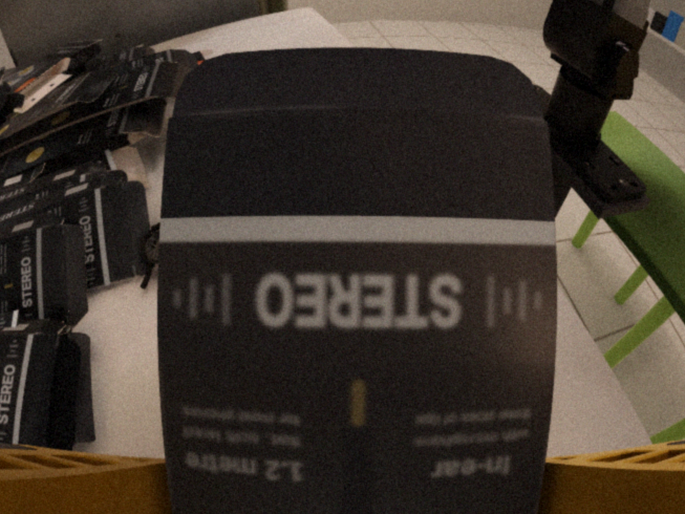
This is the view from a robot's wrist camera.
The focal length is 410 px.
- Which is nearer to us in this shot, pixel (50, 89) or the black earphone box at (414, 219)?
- the black earphone box at (414, 219)
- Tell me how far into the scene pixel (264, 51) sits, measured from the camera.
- 70 mm
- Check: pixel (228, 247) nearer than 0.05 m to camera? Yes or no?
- no
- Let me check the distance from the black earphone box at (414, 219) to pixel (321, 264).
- 17 mm
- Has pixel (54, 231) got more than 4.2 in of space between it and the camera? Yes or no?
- yes
